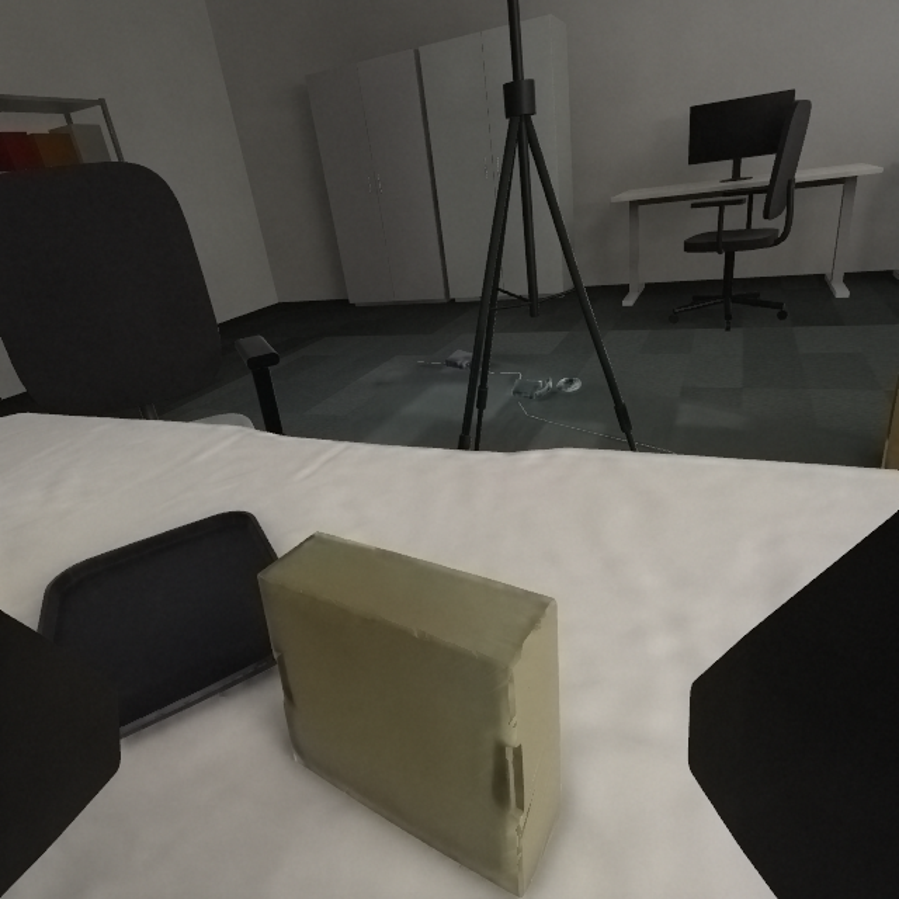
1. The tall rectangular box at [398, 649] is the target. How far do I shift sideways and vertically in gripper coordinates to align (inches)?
0.5 inches left; 1.8 inches down
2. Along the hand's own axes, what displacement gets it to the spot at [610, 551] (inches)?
4.6 inches right; 2.4 inches down; 12.9 inches forward
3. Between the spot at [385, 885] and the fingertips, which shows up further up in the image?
the fingertips
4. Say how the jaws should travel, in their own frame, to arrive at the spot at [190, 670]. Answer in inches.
5.8 inches left; 4.6 inches down; 10.4 inches forward
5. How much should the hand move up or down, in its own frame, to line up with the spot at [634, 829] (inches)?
5.1 inches down
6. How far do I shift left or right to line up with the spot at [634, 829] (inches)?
3.2 inches right
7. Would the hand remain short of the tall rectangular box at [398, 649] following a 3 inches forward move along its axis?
yes
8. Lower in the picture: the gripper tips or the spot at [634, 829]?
the spot at [634, 829]
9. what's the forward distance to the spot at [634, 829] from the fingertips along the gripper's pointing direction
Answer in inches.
about 5.9 inches
